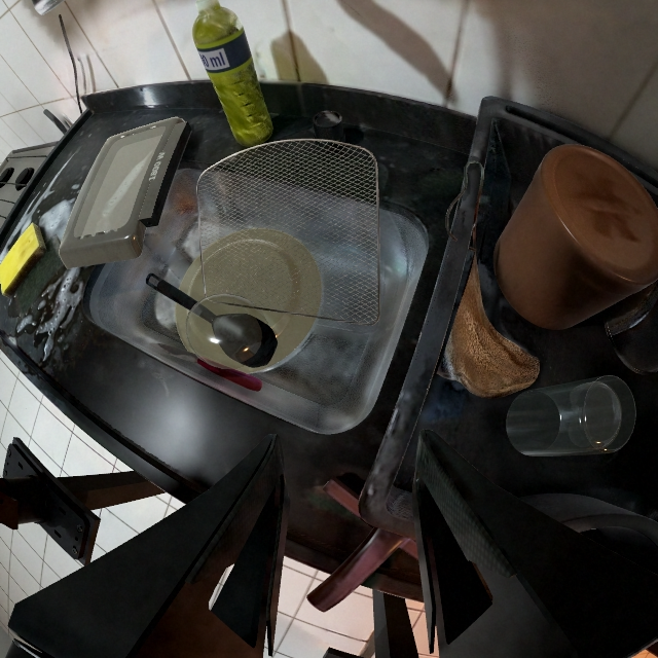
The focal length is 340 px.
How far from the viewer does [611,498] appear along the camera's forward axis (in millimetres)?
228

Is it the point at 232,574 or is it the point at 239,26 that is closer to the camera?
the point at 232,574

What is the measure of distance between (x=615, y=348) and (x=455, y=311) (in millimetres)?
192

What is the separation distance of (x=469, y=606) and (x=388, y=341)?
380 mm

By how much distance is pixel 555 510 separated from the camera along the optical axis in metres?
0.194

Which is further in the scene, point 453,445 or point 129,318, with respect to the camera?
point 129,318

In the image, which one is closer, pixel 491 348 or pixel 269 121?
pixel 491 348

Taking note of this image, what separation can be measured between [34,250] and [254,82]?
0.442 m

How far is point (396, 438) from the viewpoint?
0.203 metres

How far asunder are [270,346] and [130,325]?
0.269 meters

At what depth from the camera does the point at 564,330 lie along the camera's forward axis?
0.284 meters

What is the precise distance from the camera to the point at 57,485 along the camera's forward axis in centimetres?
31.4

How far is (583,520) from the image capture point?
0.168m

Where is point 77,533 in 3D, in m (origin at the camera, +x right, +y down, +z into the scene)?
(-0.312, 0.254, 0.285)

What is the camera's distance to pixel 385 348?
0.434 metres

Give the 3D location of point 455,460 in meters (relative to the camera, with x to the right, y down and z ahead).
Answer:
(0.030, 0.031, 0.072)

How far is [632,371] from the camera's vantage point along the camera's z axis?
0.261 metres
